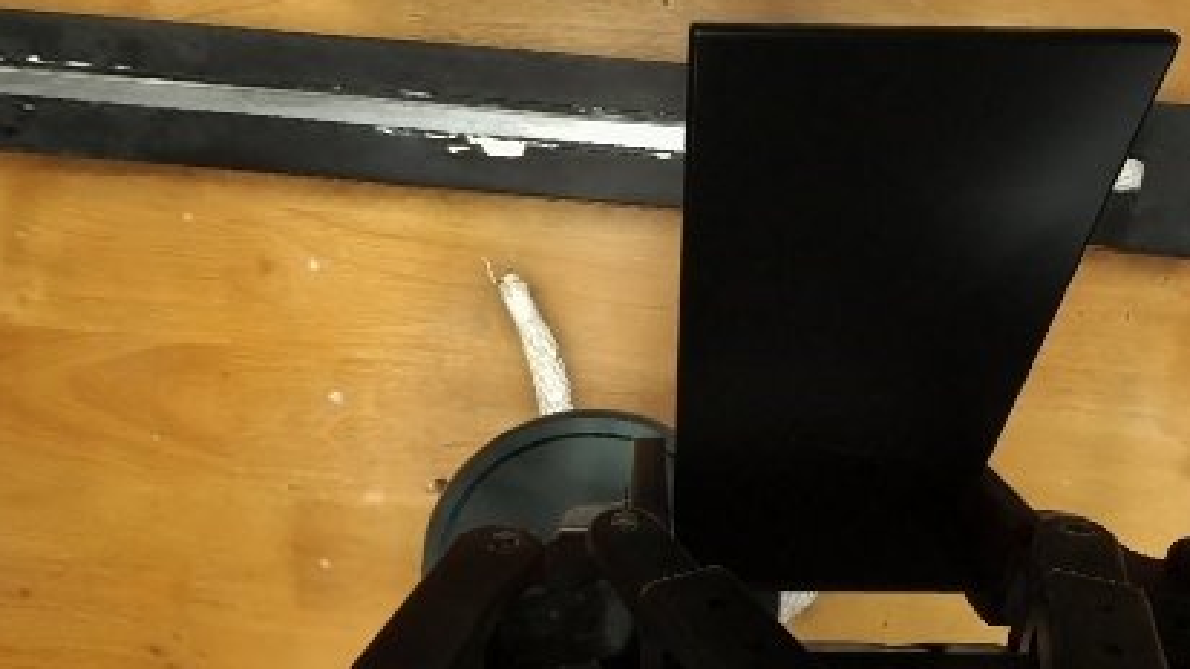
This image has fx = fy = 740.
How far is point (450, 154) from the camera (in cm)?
37.2
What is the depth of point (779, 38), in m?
0.089
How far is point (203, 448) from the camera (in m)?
0.424
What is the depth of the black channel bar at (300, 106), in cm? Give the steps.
Actual size ≈ 7.0 cm
Edge pixels: (295, 178), (307, 31)
Size in the image = √((307 − 295)² + (178 − 31)²) = 147 px
Depth = focal length × actual size / size in the image = 740 × 7.0 / 147 = 35.2 cm
